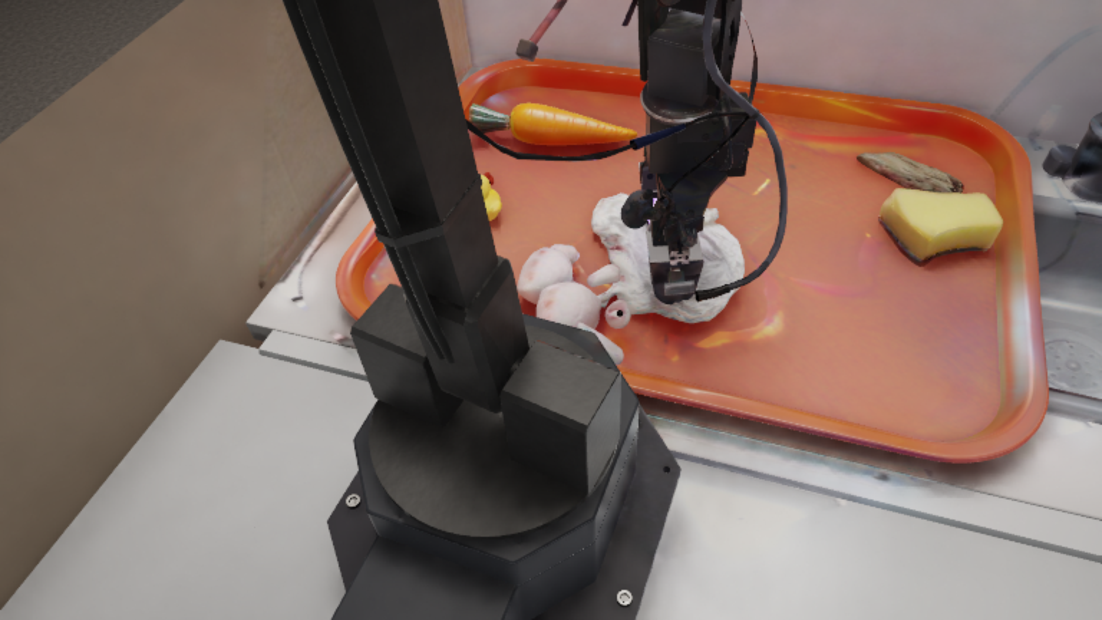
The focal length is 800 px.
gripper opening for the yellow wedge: 4.0 centimeters
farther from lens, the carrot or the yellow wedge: the carrot
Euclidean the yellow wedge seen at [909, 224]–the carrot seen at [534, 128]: 25.9 centimeters
